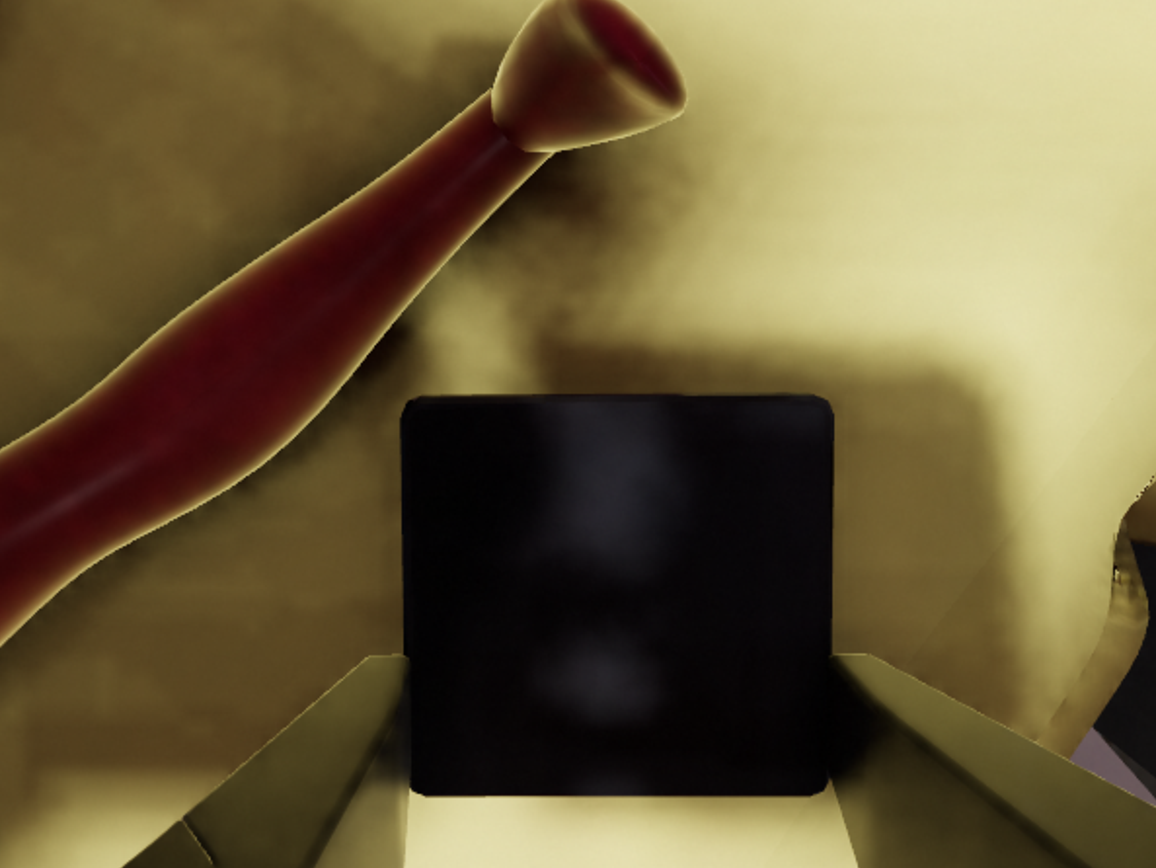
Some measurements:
**How wide is the dark grey rectangular slab from the gripper's point of view? I need it in metres. Round it. Digits only.**
0.04

**Let me know the depth of the dark grey rectangular slab. I need it in metres. Round it. Digits only.**
0.10

